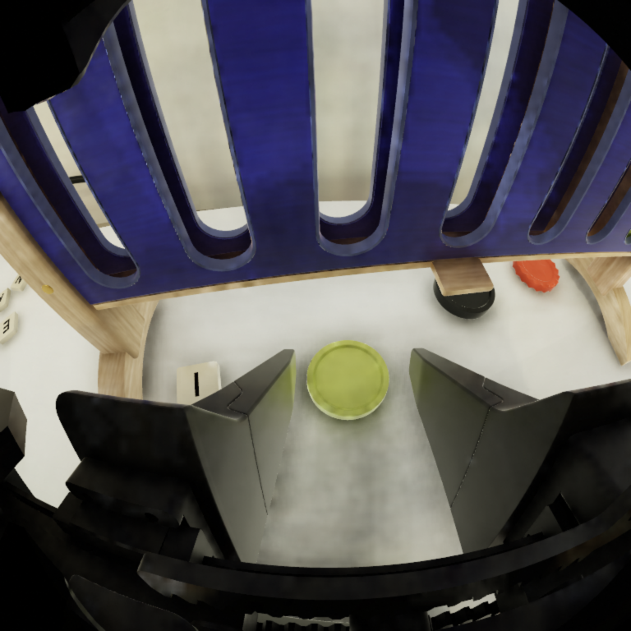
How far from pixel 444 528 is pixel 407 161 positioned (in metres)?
0.120

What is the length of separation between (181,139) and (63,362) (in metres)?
0.181

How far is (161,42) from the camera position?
132 millimetres

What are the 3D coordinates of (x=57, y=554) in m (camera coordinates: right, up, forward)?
(-0.046, -0.042, 0.030)

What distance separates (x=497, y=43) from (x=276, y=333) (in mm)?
234

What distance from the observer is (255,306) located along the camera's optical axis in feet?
0.484

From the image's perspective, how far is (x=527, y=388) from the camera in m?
0.117

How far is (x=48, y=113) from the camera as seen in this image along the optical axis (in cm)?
15.4

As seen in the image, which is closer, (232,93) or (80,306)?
(232,93)

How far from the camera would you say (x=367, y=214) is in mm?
90

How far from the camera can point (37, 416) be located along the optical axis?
115 mm

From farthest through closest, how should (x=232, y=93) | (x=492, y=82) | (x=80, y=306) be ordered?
(x=492, y=82), (x=80, y=306), (x=232, y=93)

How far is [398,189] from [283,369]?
5.7 cm

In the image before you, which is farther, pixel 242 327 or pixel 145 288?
pixel 242 327

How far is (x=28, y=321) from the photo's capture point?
149 millimetres

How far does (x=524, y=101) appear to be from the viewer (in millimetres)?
56

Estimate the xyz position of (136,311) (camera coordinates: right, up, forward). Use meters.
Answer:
(-0.078, 0.002, 0.120)
